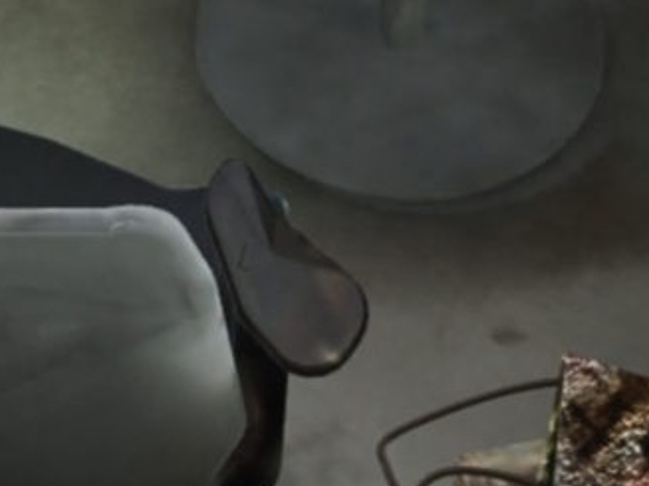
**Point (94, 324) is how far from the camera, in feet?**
10.1 feet.

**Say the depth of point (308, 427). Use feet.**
13.4 feet.

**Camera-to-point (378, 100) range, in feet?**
14.5 feet.

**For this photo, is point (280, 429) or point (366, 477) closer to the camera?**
Point (280, 429).

